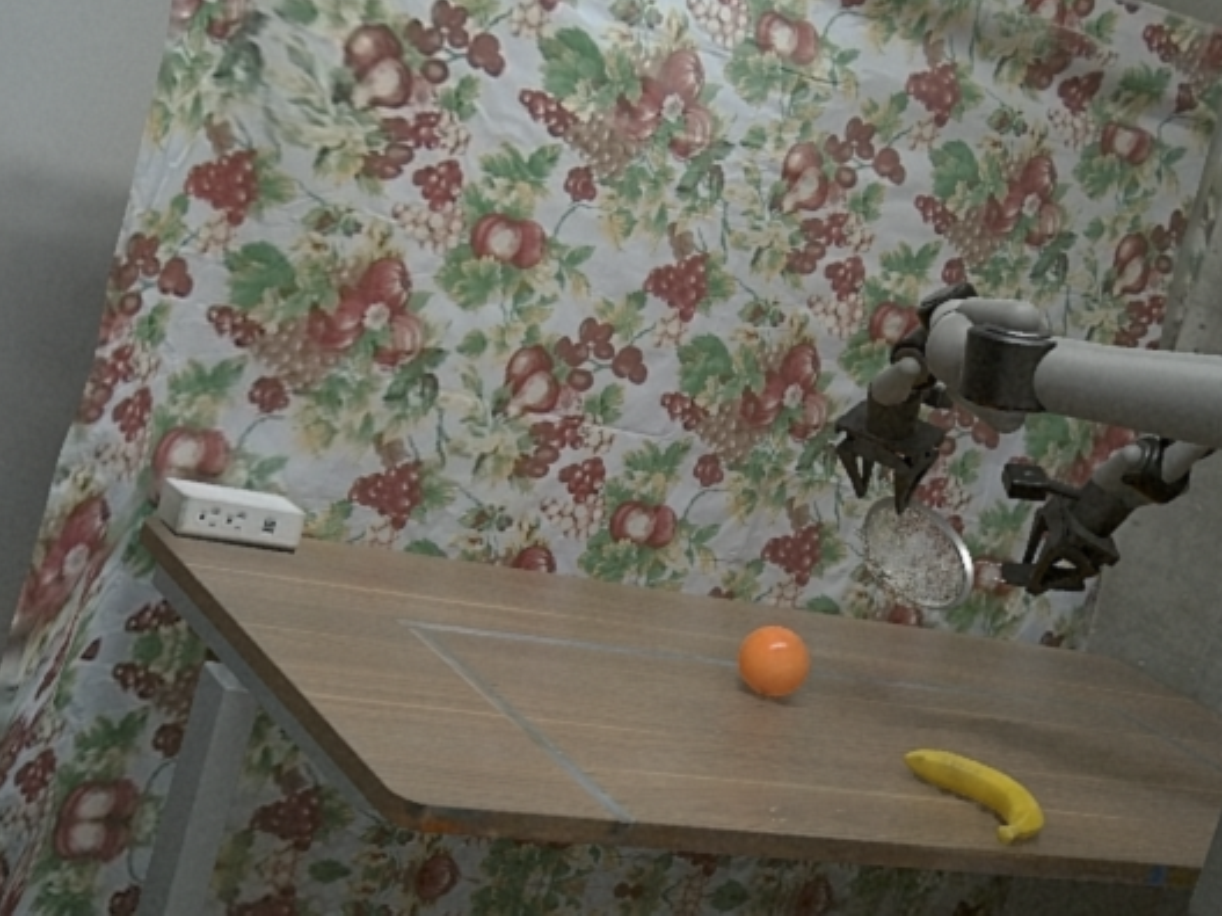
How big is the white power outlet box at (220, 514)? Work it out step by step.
Actual span ≈ 15.7 cm
Edges: (160, 505), (303, 527)
Apparent span = √((303 − 160)² + (527 − 505)²) = 145 px
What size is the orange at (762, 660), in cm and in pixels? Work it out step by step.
Actual span ≈ 7.6 cm
Edges: (737, 660), (808, 660)
Apparent span = 808 − 737 = 71 px
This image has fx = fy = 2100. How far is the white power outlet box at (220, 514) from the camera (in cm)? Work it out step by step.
Distance from the camera = focal length × actual span / apparent span = 2100 × 15.7 / 145 = 227.4 cm
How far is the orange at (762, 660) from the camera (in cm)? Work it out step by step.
Distance from the camera = focal length × actual span / apparent span = 2100 × 7.6 / 71 = 224.8 cm
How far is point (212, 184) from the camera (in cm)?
221.6
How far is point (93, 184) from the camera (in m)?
2.872
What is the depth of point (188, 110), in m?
2.169
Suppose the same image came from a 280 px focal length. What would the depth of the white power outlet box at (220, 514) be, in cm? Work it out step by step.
Distance from the camera = focal length × actual span / apparent span = 280 × 15.7 / 145 = 30.3 cm
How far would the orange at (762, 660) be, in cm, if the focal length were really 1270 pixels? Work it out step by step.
Distance from the camera = focal length × actual span / apparent span = 1270 × 7.6 / 71 = 135.9 cm
